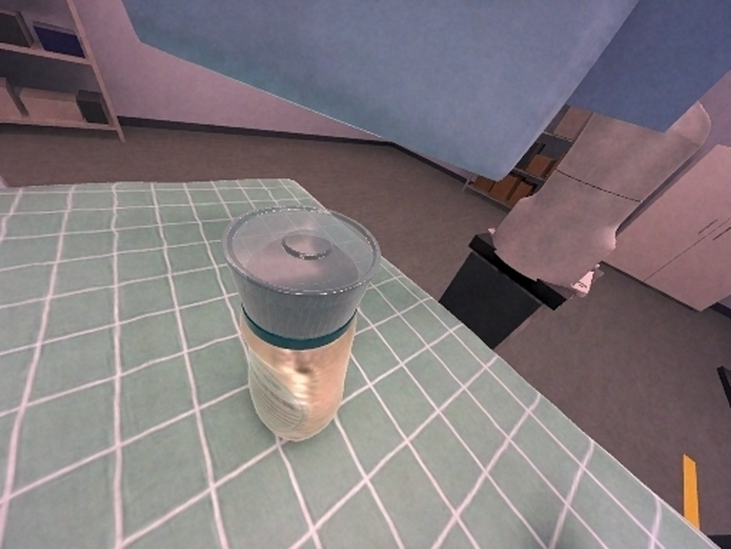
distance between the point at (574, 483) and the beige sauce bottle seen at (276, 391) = 239 mm
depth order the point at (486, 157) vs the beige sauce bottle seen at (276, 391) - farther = the beige sauce bottle seen at (276, 391)
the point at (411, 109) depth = 79 mm
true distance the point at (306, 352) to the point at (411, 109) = 95 mm
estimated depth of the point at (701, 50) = 83 mm
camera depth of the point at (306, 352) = 88 mm
